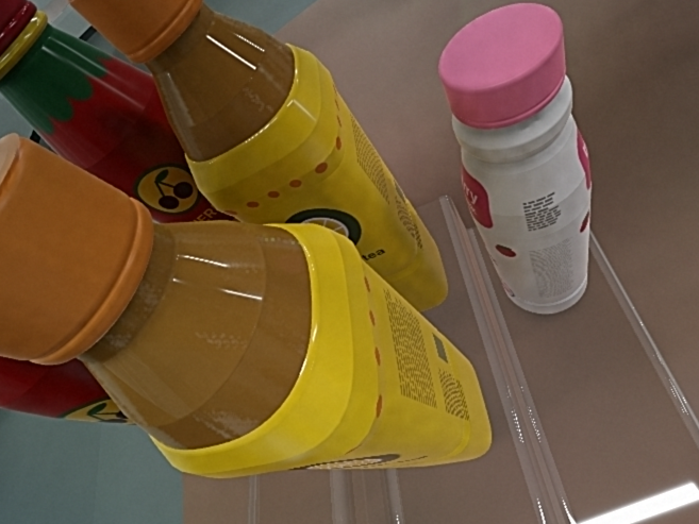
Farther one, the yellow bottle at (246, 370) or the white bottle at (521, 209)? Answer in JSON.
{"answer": "white bottle"}

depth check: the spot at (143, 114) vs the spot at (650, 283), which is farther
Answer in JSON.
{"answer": "spot at (650, 283)"}

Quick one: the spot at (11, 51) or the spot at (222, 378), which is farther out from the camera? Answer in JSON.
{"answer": "spot at (11, 51)"}

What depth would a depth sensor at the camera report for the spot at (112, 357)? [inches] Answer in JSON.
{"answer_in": 2.5}

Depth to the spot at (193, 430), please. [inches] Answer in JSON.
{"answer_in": 2.8}

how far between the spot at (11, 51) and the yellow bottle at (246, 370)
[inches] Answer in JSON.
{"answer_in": 5.7}

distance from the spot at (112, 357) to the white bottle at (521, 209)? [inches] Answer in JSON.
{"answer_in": 6.1}

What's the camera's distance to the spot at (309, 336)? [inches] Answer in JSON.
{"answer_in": 3.0}

